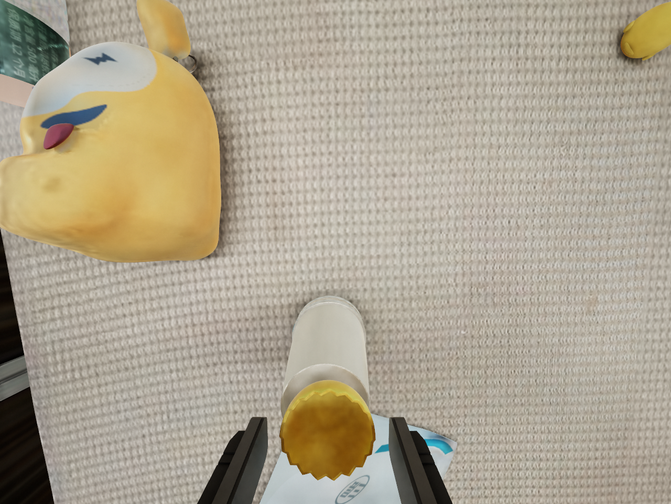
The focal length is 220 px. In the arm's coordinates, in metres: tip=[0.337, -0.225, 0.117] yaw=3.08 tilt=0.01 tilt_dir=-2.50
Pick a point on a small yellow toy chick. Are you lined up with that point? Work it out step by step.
Small yellow toy chick: at (636, 38)
Where the gripper would land: (329, 406)
Gap right in the picture ≈ 0.277 m
Gap up in the picture ≈ 0.275 m
Picture right, in the arm's axes = (cos(yaw), sin(yaw)) = (cos(3.08), sin(3.08)) = (-0.998, 0.062)
Picture up, in the arm's axes = (-sin(yaw), cos(yaw)) = (-0.062, -0.998)
Move = gap right × picture right + gap up × picture up = 0.277 × (-0.998, 0.062) + 0.275 × (-0.062, -0.998) = (-0.293, -0.257) m
New position = tip + move = (0.337, -0.225) + (-0.293, -0.257) = (0.044, -0.482) m
Distance to move = √((-0.293)² + (-0.257)²) = 0.390 m
Lined up (within 0.02 m)? 0.390 ≥ 0.02, so no
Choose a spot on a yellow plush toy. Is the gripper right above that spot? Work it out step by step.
Yellow plush toy: at (139, 126)
Where the gripper would land: (329, 406)
Gap right in the picture ≈ -0.113 m
Gap up in the picture ≈ 0.165 m
Picture right, in the arm's axes = (cos(yaw), sin(yaw)) = (cos(3.08), sin(3.08)) = (-0.998, 0.062)
Picture up, in the arm's axes = (-sin(yaw), cos(yaw)) = (-0.062, -0.998)
Move = gap right × picture right + gap up × picture up = -0.113 × (-0.998, 0.062) + 0.165 × (-0.062, -0.998) = (0.103, -0.172) m
New position = tip + move = (0.337, -0.225) + (0.103, -0.172) = (0.440, -0.397) m
Distance to move = √(0.103² + (-0.172)²) = 0.200 m
Lined up (within 0.02 m)? 0.200 ≥ 0.02, so no
